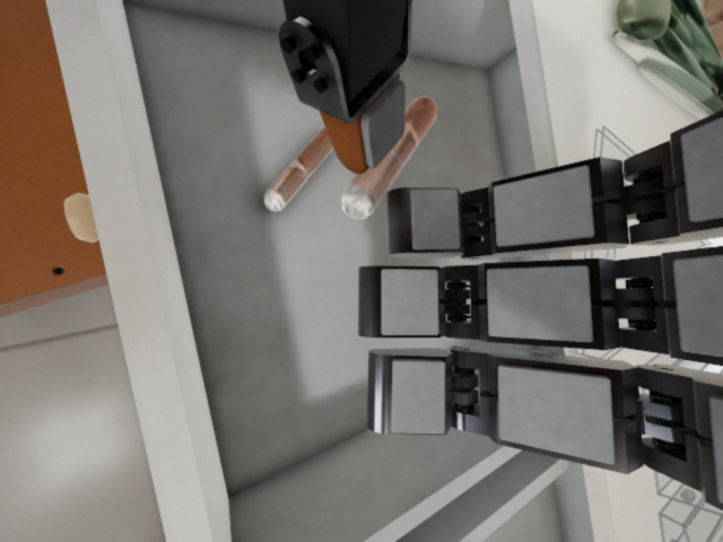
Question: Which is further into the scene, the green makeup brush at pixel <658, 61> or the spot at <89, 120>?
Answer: The green makeup brush at pixel <658, 61>.

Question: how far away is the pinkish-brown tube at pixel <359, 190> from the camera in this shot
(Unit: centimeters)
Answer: Its depth is about 11.7 cm.

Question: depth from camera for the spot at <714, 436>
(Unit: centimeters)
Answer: About 7.6 cm from the camera.

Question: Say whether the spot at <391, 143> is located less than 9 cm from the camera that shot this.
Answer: No

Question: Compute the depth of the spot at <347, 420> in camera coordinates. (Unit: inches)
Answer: Its depth is about 8.7 in.

